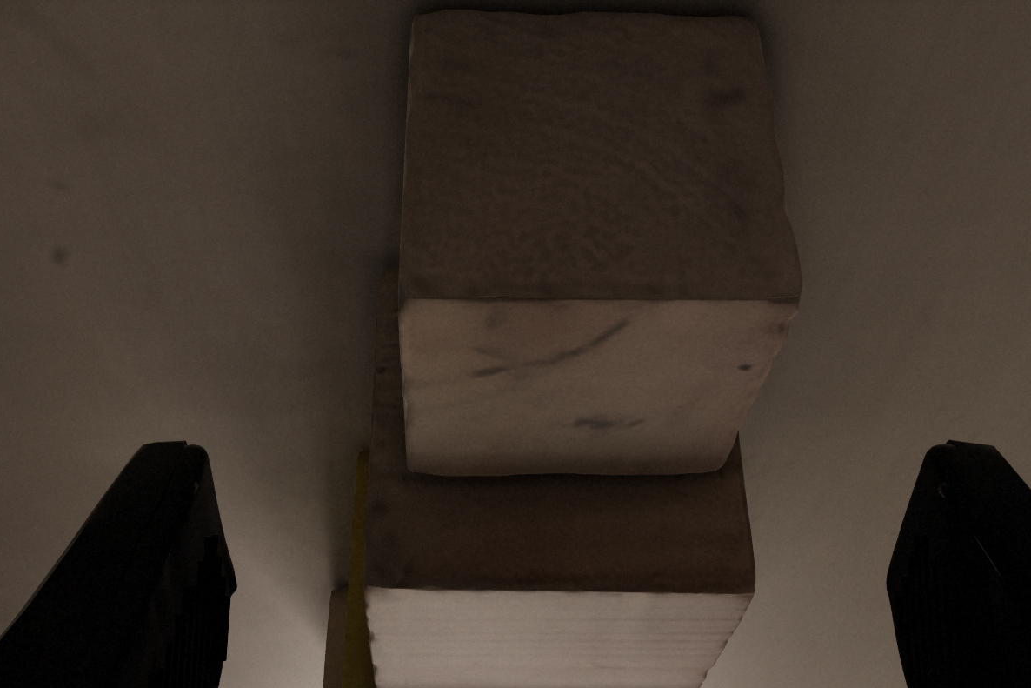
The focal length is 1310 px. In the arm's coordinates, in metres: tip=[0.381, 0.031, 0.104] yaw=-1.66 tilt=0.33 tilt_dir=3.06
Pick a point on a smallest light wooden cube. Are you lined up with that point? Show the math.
Smallest light wooden cube: pixel (656, 239)
Where the gripper would land: (555, 389)
Gap right in the picture ≈ 0.009 m
Gap up in the picture ≈ 0.018 m
Picture right, in the arm's axes = (cos(yaw), sin(yaw)) = (cos(-1.66), sin(-1.66)) = (-0.089, -0.996)
Picture up, in the arm's axes = (-sin(yaw), cos(yaw)) = (0.996, -0.089)
Move = gap right × picture right + gap up × picture up = 0.009 × (-0.089, -0.996) + 0.018 × (0.996, -0.089) = (0.017, -0.011) m
Target = tip + move = (0.381, 0.031) + (0.017, -0.011) = (0.398, 0.020) m
Length of the move = √(0.017² + (-0.011)²) = 0.02025 m
Lined up (within 0.02 m)? 0.02025 ≥ 0.02, so no
